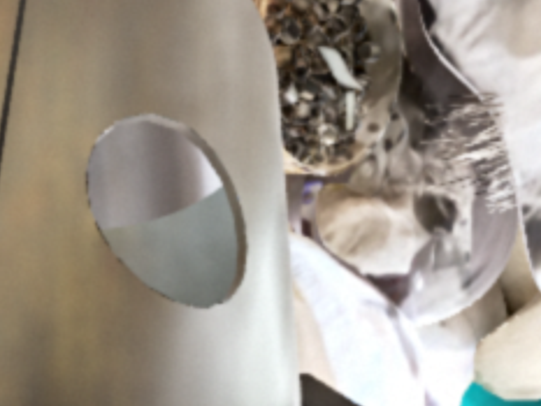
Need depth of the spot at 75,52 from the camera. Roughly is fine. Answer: About 7 cm
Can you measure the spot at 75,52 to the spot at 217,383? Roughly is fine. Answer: About 4 cm
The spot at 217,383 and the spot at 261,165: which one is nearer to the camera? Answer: The spot at 217,383
